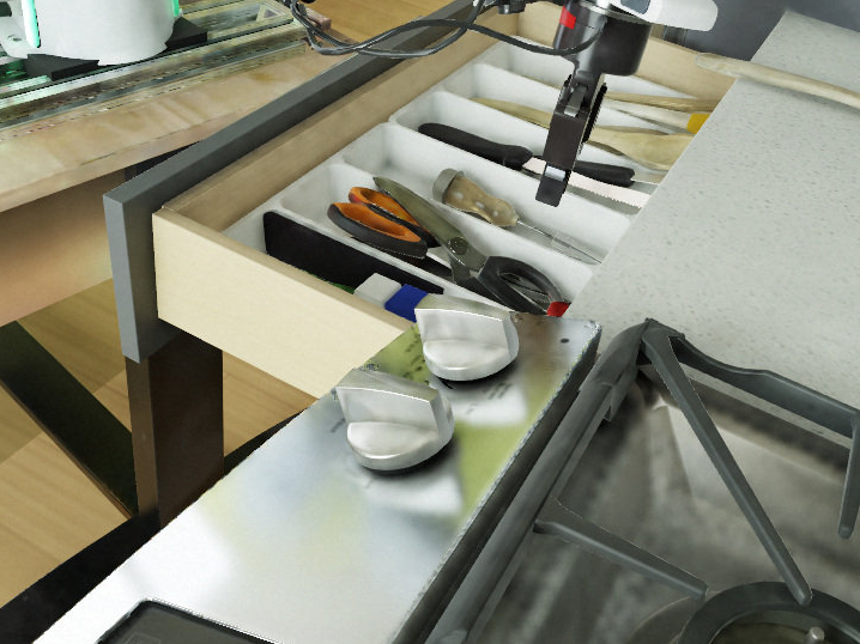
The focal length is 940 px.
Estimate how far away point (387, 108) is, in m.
0.957
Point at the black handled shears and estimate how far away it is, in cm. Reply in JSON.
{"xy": [490, 289], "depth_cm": 78.3}
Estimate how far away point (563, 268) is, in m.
0.811
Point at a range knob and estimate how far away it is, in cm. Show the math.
Pixel: (409, 420)
Edge pixels: (347, 427), (450, 404)
Apparent size = √((450 - 347)² + (427 - 404)²) = 106 px
Real size ≈ 5.0 cm
Distance from the camera = focal length × real size / apparent size = 940 × 5.0 / 106 = 44.3 cm
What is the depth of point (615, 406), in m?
0.490
